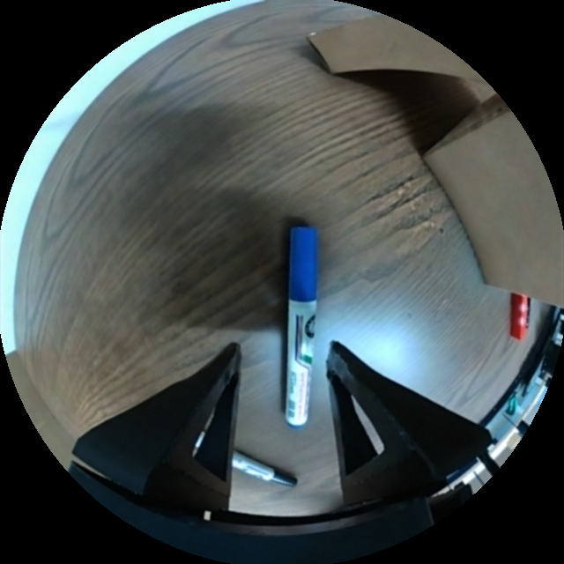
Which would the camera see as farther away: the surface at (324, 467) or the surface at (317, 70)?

The surface at (324, 467)

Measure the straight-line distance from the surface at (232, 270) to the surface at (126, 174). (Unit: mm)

Approx. 117 mm

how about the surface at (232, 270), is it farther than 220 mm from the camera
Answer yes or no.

No

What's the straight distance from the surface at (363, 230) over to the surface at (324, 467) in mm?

Approx. 245 mm

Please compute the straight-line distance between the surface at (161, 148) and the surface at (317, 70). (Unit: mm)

Approx. 134 mm

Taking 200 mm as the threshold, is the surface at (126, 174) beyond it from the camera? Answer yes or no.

No

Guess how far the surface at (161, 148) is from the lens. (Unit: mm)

Approx. 100 mm

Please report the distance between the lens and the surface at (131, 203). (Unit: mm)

Approx. 106 mm

